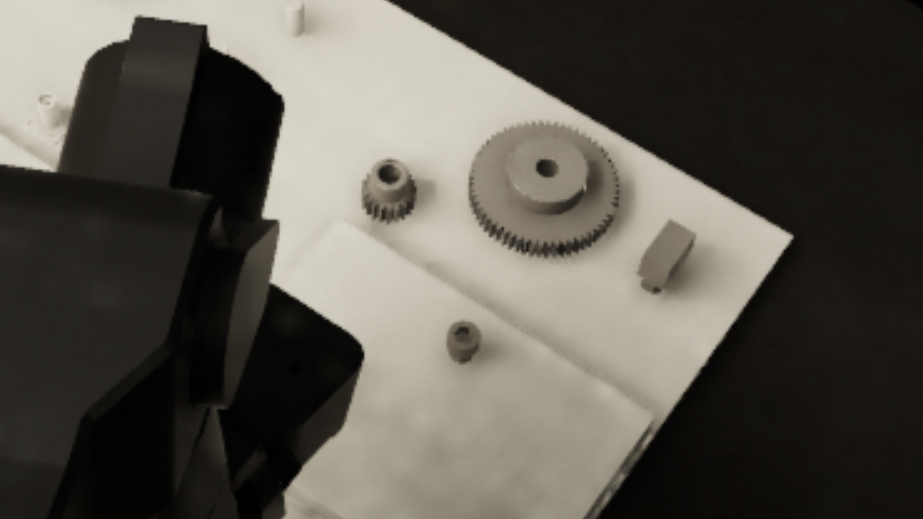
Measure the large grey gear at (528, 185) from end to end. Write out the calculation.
Real span ≈ 6.3 cm
Endpoints: (469, 172), (618, 206)
Span in the image = √((618 − 469)² + (206 − 172)²) = 153 px
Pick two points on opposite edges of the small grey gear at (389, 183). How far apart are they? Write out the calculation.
Real span ≈ 2.6 cm
Endpoints: (389, 159), (389, 223)
Span in the image = 223 − 159 = 64 px
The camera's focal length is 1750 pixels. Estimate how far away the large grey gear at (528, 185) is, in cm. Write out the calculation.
Distance from the camera = focal length × real span ÷ span in the image = 1750 × 6.3 ÷ 153 = 72.1 cm
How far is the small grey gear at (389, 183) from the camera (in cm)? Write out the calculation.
Distance from the camera = focal length × real span ÷ span in the image = 1750 × 2.6 ÷ 64 = 71.1 cm
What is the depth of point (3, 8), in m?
0.772
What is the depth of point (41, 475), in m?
0.317
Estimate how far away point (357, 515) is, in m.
0.643
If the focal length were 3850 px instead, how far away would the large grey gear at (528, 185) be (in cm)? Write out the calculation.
Distance from the camera = focal length × real span ÷ span in the image = 3850 × 6.3 ÷ 153 = 158.5 cm
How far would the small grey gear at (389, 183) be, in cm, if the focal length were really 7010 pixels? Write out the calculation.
Distance from the camera = focal length × real span ÷ span in the image = 7010 × 2.6 ÷ 64 = 284.8 cm
